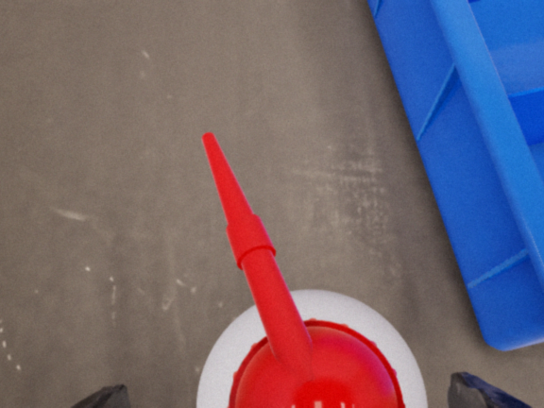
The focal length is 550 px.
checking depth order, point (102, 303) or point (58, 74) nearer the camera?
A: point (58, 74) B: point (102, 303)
B

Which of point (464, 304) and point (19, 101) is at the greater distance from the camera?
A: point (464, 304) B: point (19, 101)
B

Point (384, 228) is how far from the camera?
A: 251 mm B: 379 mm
A

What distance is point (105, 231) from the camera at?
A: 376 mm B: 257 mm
B

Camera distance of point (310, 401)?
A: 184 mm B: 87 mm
B

